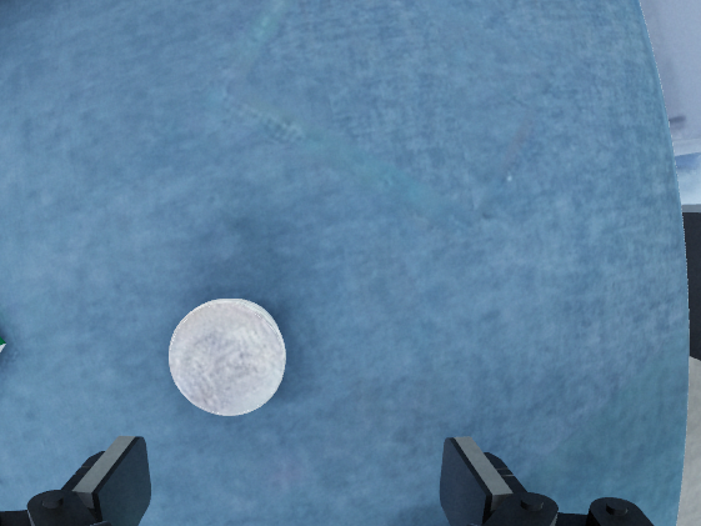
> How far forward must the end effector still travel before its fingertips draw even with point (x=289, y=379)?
13.4 cm.
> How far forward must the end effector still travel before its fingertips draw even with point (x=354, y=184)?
13.4 cm.
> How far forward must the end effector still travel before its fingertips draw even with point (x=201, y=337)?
9.7 cm.
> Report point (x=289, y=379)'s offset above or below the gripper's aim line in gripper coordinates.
1.5 cm down.
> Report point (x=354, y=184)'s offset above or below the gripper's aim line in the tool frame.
9.0 cm up.
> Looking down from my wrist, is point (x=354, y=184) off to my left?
Nope.
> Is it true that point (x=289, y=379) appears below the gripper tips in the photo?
Nope.
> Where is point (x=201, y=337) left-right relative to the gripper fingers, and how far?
4.6 cm left.
